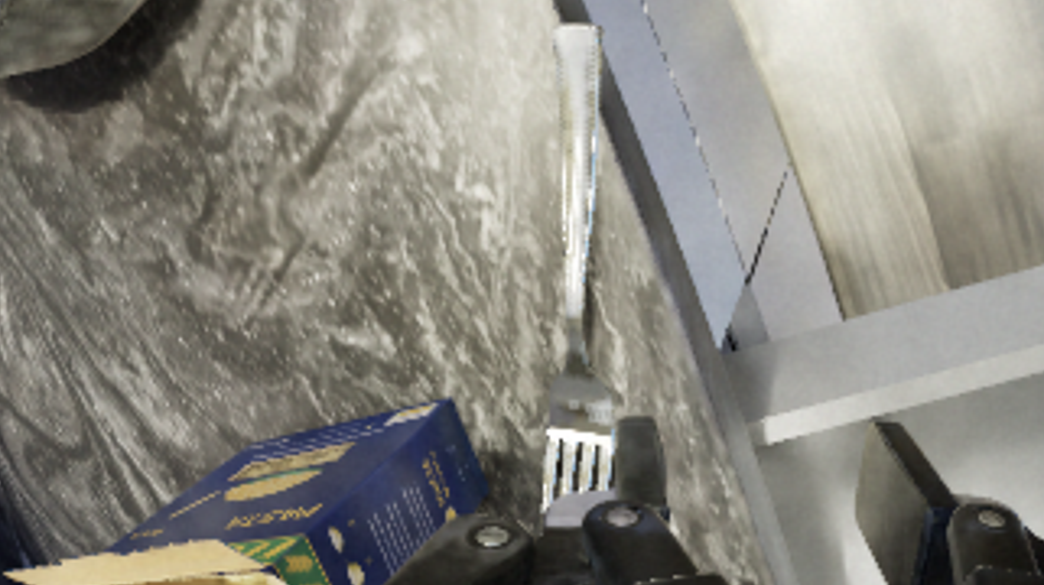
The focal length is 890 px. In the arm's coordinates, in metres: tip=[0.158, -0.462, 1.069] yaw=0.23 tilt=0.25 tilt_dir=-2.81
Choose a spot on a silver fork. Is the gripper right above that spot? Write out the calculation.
Silver fork: pixel (570, 414)
Where the gripper would land: (817, 114)
Gap right in the picture ≈ -0.072 m
Gap up in the picture ≈ -0.054 m
Picture right, in the arm's axes = (cos(yaw), sin(yaw)) = (cos(0.23), sin(0.23)) = (0.974, 0.228)
Picture up, in the arm's axes = (-sin(yaw), cos(yaw)) = (-0.228, 0.974)
Move = gap right × picture right + gap up × picture up = -0.072 × (0.974, 0.228) + (-0.054) × (-0.228, 0.974) = (-0.058, -0.069) m
Target = tip + move = (0.158, -0.462) + (-0.058, -0.069) = (0.100, -0.531) m
Distance to move = √((-0.058)² + (-0.069)²) = 0.090 m
Lined up (within 0.02 m)? 0.090 ≥ 0.02, so no
